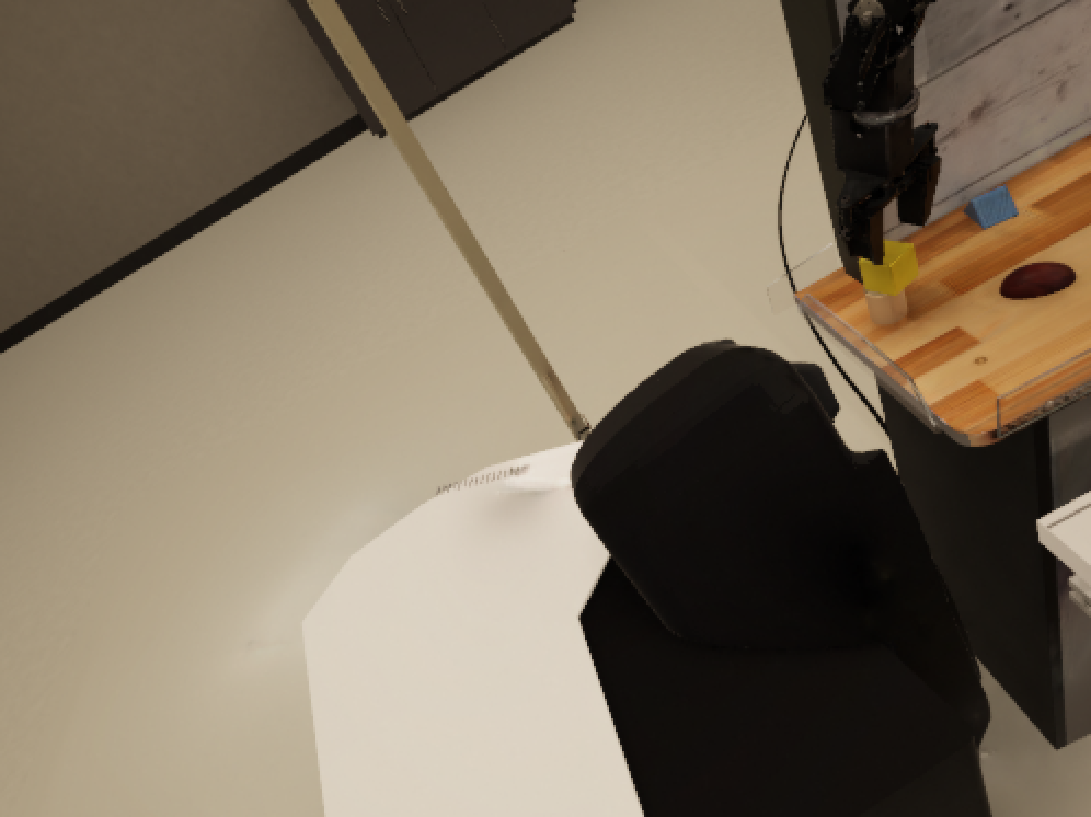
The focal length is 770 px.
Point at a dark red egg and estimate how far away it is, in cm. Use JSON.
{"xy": [1035, 285], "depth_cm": 57.0}
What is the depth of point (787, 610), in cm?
50.4
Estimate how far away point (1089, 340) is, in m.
0.525
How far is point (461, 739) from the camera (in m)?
0.589
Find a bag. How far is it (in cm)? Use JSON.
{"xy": [752, 480], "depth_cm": 47.4}
